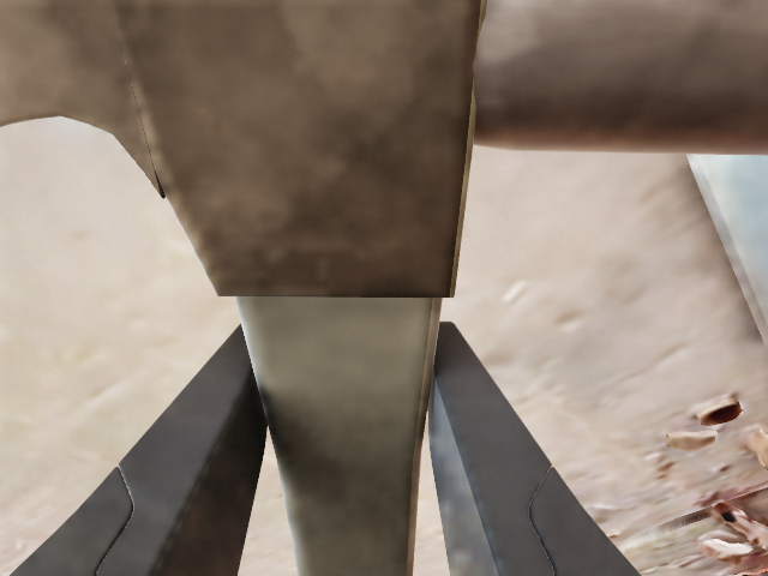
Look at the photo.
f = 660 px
The distance separating the shaving near x=755, y=534 from the fingertips is 0.243 m.
The loose shaving near x=724, y=412 is located 0.167 m from the end effector's fingertips.
